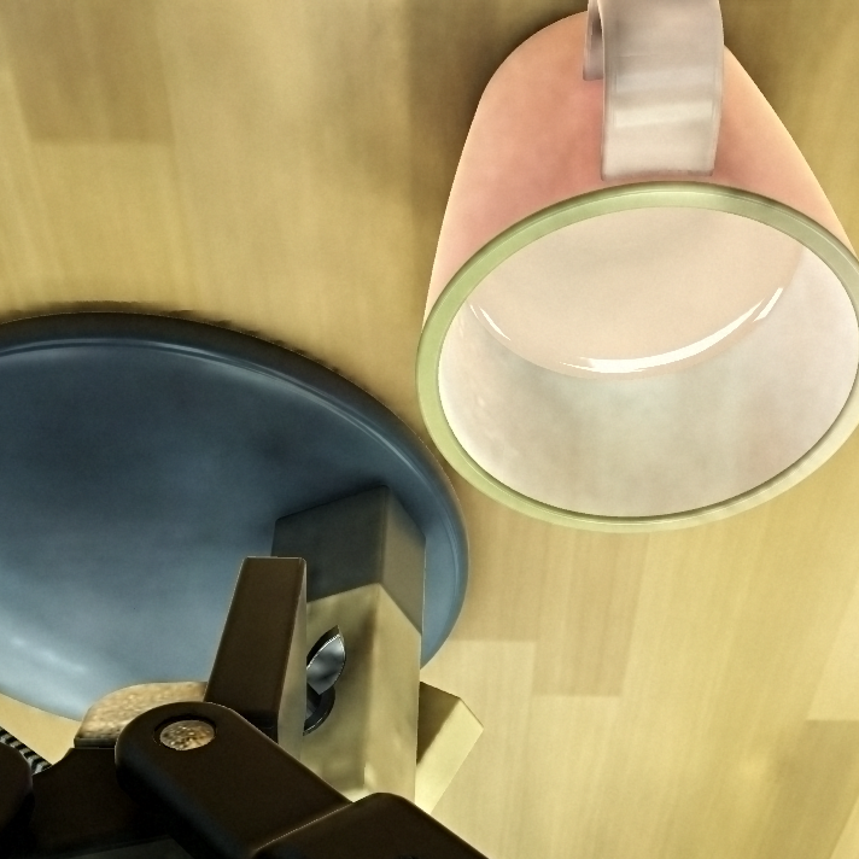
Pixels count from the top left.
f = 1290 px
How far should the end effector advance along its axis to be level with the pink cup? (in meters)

approx. 0.049 m

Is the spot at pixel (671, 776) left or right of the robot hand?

right

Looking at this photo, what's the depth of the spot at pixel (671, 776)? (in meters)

approx. 0.387 m

